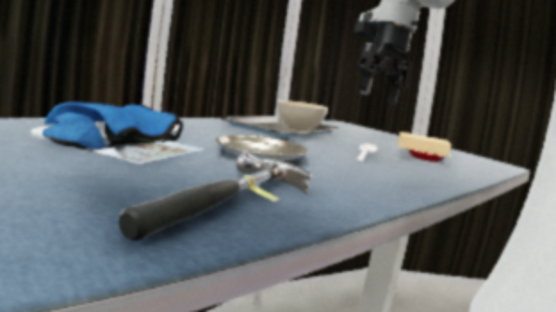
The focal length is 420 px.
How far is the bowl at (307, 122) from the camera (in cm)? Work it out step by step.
Real size ≈ 10.3 cm
Opposite edges: (278, 113), (323, 118)
Apparent size = √((323 - 278)² + (118 - 113)²) = 45 px
Depth = focal length × real size / apparent size = 420 × 10.3 / 45 = 96.1 cm
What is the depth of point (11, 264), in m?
0.212
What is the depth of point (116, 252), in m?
0.257
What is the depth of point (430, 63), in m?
1.633
